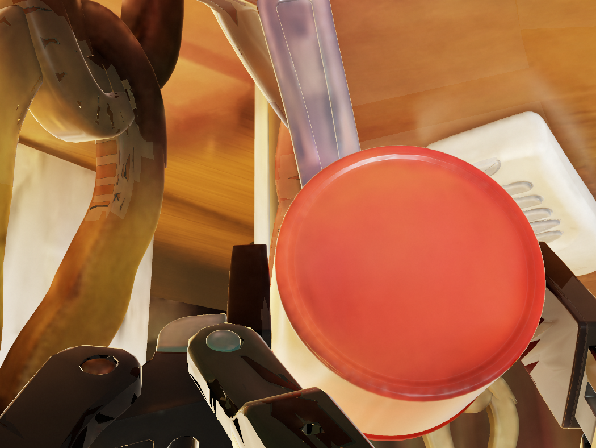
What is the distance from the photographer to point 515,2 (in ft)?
0.76

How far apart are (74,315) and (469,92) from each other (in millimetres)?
206

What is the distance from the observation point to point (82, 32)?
1.237 feet

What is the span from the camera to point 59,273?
377 millimetres

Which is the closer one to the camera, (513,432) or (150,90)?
(150,90)

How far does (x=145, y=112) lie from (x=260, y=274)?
28.1 centimetres

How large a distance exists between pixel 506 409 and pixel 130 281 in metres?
0.75

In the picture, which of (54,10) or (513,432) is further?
(513,432)

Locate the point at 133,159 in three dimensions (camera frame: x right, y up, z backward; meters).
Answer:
(-0.084, 0.033, -0.404)

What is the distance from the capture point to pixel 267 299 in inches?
5.46

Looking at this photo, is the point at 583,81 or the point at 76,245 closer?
the point at 583,81

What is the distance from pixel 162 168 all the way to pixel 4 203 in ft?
0.35

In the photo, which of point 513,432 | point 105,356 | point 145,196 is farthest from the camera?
point 513,432

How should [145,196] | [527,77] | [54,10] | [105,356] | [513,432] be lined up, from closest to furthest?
[105,356]
[527,77]
[54,10]
[145,196]
[513,432]

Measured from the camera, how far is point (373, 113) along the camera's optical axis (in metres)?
0.29

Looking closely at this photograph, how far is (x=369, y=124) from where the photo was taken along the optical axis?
293 millimetres

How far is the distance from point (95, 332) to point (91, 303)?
0.045 feet

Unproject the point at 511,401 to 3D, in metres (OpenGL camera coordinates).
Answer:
(0.281, -0.232, -1.033)

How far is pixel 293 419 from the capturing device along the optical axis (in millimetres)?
95

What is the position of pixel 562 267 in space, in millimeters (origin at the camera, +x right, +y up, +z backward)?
(52, -8, -153)

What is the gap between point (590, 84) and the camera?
0.893 ft

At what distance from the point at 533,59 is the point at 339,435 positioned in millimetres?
198

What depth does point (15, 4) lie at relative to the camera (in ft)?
1.14
